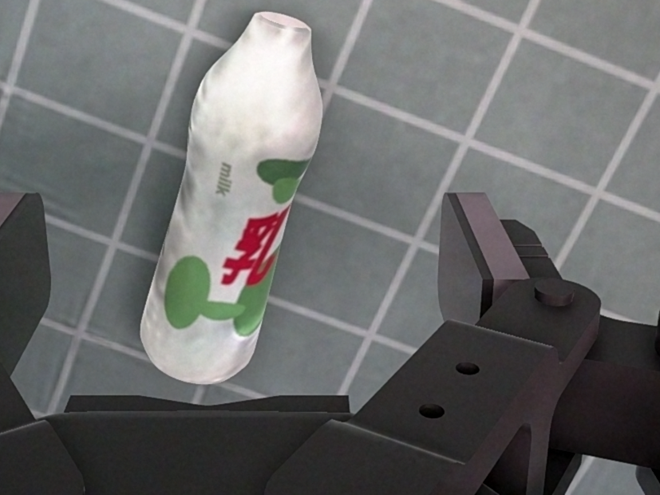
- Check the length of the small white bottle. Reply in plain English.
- Roughly 11.7 centimetres at its longest.
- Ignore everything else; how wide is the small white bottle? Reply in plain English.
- That'd be about 3.3 centimetres.
